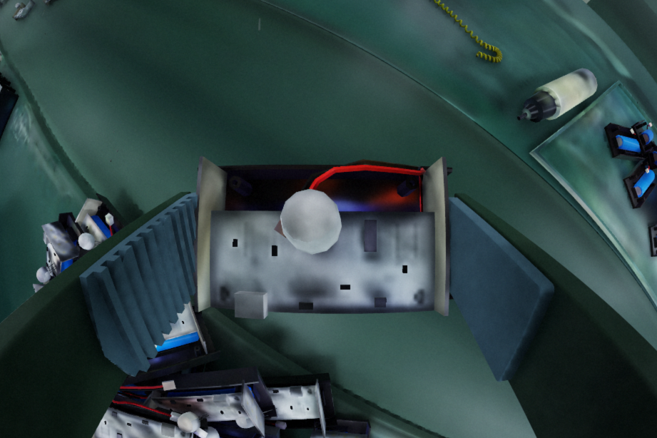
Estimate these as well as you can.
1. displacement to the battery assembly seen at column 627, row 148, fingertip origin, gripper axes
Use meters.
0.391 meters to the right, 0.027 meters up, 0.186 meters forward
